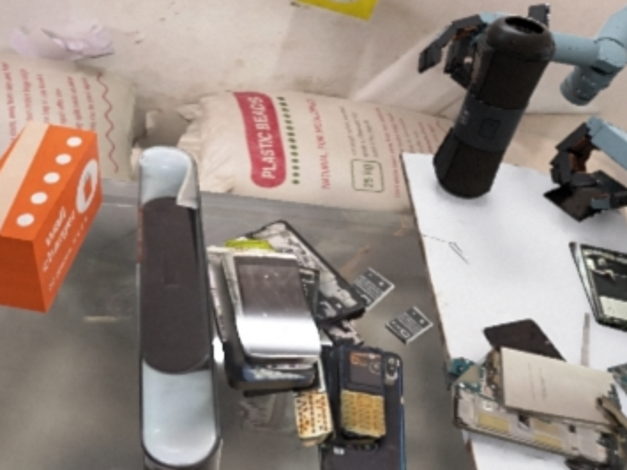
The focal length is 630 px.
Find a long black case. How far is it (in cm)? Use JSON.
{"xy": [166, 274], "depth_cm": 66.8}
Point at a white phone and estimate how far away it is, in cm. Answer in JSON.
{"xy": [267, 333], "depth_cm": 65.0}
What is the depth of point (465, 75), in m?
1.034
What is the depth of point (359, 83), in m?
1.863
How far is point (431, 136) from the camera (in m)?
1.711
